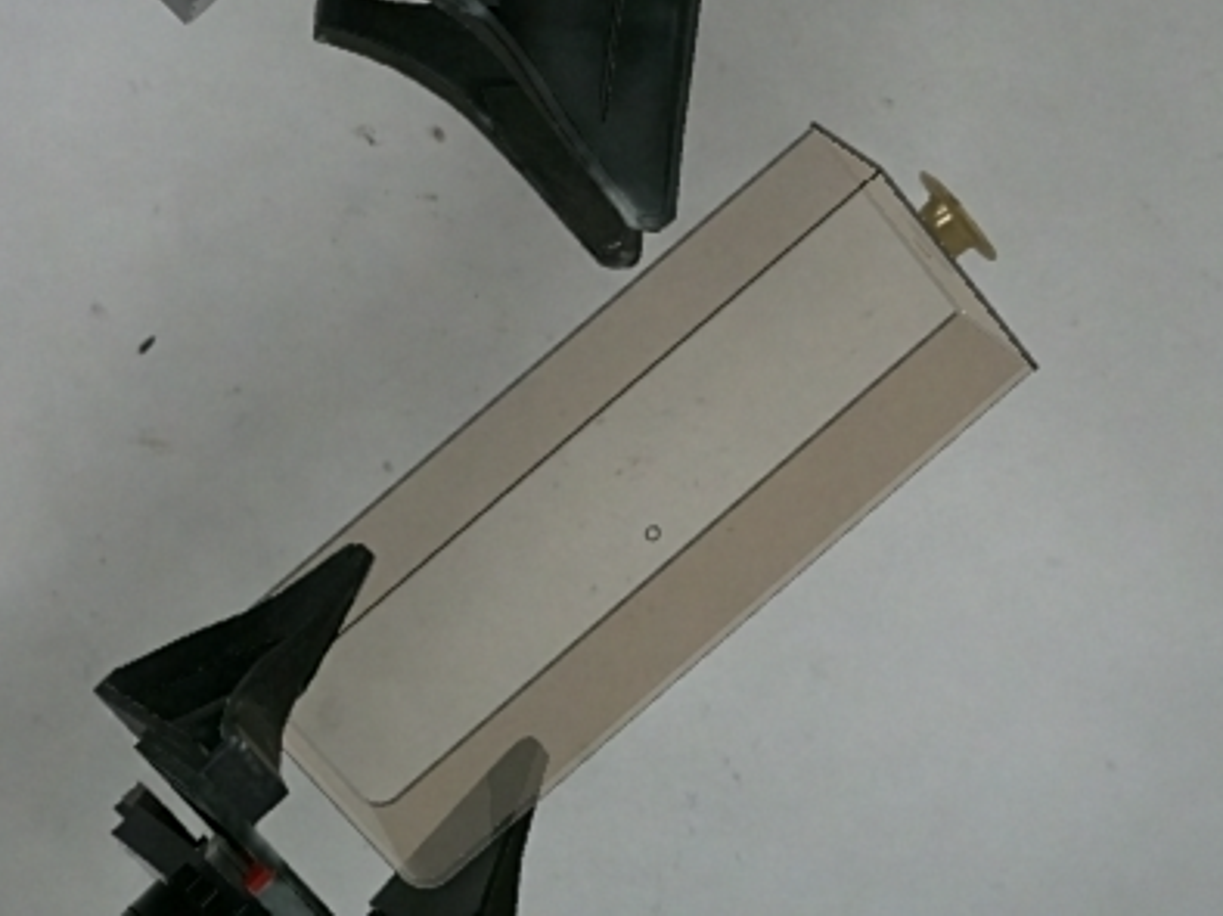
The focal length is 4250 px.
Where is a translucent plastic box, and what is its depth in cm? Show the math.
Location: (706, 448)
Opposite edges: (310, 776), (964, 209)
Apparent size = √((964 - 310)² + (776 - 209)²) = 866 px
Real size ≈ 23.6 cm
Distance = focal length × real size / apparent size = 4250 × 23.6 / 866 = 115.8 cm
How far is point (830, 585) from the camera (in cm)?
159.9
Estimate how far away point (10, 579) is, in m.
1.584
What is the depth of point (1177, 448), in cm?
161.3
